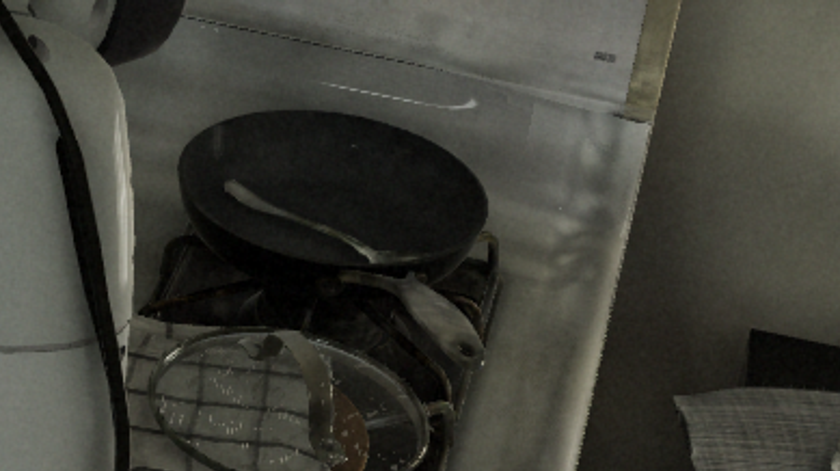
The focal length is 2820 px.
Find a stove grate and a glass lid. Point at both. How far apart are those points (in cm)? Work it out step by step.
Stove grate: pixel (448, 426), depth: about 173.7 cm
Glass lid: pixel (262, 411), depth: about 162.8 cm
Gap across the image: about 11.8 cm
Depth gap = 173.7 - 162.8 = 10.9 cm
Total distance = sqrt(gap across the image^2 + depth gap^2) = sqrt(11.8^2 + 10.9^2) = 16.1 cm
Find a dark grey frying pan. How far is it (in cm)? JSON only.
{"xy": [389, 184], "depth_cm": 192.7}
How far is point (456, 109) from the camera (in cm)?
196.7
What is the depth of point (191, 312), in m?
1.889
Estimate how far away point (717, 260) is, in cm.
222.3
